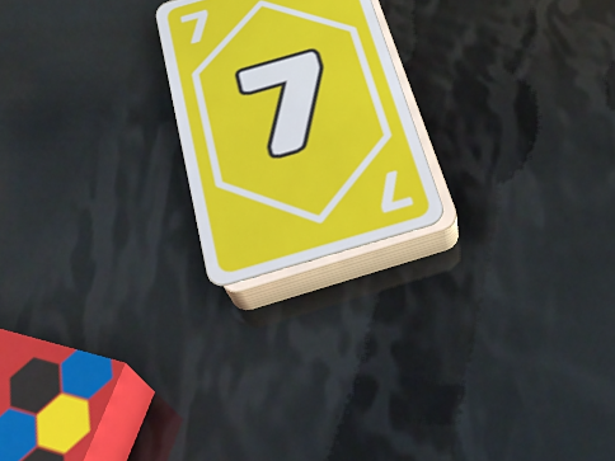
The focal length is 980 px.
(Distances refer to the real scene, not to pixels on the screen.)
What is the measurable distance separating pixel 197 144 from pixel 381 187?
0.157 feet

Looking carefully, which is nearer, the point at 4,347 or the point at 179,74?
the point at 4,347

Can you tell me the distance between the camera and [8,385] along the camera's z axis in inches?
8.34

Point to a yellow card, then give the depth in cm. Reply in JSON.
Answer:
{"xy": [329, 98], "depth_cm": 24.2}

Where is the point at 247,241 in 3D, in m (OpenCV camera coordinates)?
(-0.014, 0.003, 0.228)

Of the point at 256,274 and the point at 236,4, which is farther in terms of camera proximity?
the point at 236,4

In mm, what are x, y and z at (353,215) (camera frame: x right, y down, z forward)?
(11, -4, 226)

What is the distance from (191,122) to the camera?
9.68 inches

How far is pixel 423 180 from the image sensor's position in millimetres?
227

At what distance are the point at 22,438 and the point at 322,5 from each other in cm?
12.8

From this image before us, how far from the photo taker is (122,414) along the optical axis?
214mm

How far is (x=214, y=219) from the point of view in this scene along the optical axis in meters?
0.232

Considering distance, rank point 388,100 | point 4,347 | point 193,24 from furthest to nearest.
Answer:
point 193,24 → point 388,100 → point 4,347

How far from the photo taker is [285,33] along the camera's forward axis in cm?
25.4

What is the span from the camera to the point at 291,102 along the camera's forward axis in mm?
243

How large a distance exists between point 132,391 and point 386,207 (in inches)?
2.72

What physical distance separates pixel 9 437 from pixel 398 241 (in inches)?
3.60

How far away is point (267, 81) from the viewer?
0.812 feet
